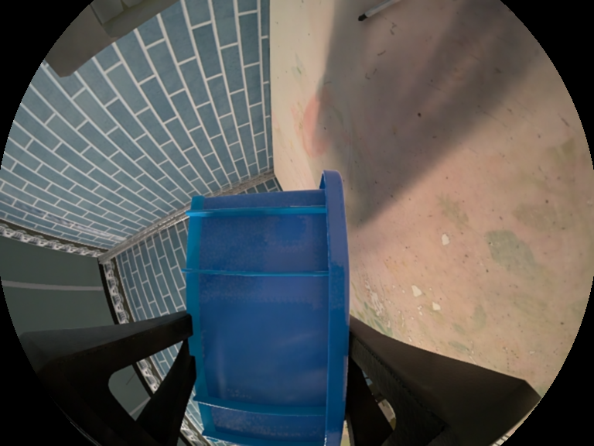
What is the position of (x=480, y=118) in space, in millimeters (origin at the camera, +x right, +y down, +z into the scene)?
(108, -61, 77)

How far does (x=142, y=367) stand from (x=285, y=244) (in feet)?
3.402

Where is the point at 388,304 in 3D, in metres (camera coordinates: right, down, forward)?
(0.155, 0.138, 0.309)

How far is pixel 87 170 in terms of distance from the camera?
30.5 cm

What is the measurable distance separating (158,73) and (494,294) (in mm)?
537

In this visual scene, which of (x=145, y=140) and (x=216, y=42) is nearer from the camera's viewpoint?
(x=216, y=42)

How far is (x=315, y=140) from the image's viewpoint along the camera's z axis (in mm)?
314

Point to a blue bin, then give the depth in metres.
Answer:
[280,262], 0.072 metres

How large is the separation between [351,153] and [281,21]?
9.07 inches

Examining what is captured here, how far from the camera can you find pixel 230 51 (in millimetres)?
284

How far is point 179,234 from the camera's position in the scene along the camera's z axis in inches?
29.24

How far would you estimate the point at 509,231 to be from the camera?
0.084 meters

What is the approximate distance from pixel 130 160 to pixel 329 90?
0.486m

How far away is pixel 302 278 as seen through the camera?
0.071 metres

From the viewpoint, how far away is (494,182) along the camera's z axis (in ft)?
0.283

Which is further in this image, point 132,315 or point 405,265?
point 132,315

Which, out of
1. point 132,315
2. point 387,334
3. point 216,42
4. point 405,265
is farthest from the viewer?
point 132,315

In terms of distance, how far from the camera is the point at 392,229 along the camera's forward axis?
225 mm
